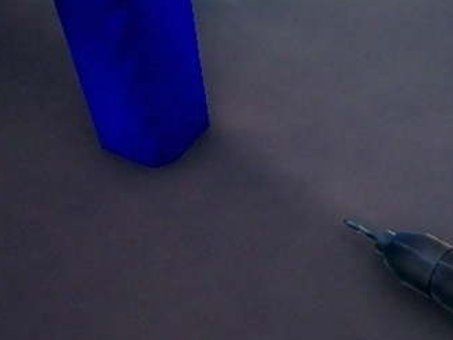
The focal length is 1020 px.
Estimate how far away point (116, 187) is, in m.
0.563
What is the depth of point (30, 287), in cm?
52.1
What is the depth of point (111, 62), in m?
0.529
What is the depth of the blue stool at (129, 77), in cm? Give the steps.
True size ≈ 6.7 cm
Endpoints: (80, 85), (201, 67)
Size in pixels = √((201 − 80)² + (85 − 67)²) = 122 px
Depth = focal length × true size ÷ size in pixels = 1020 × 6.7 ÷ 122 = 56.0 cm
